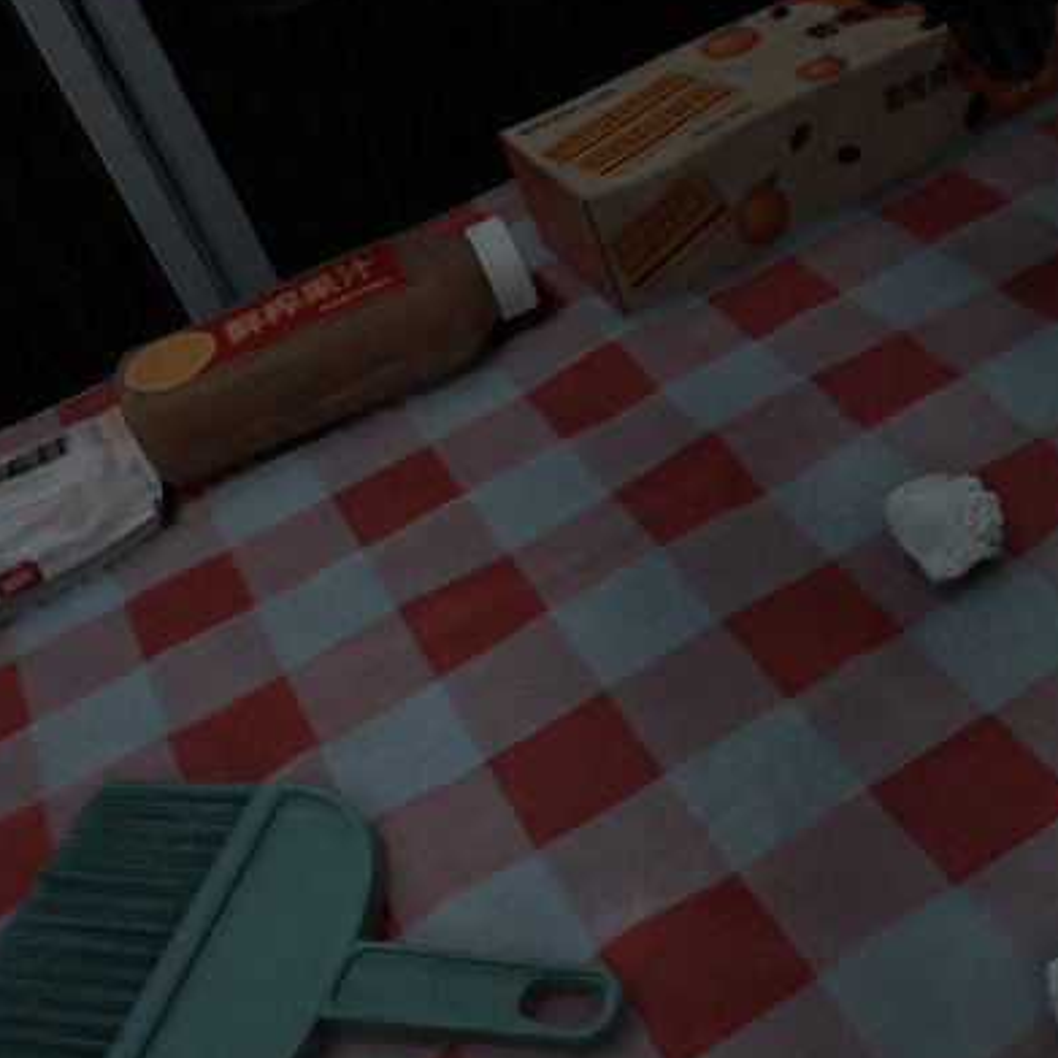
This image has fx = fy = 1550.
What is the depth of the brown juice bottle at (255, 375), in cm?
57.4
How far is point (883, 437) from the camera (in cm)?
51.0
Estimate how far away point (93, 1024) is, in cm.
40.1
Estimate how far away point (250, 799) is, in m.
0.446
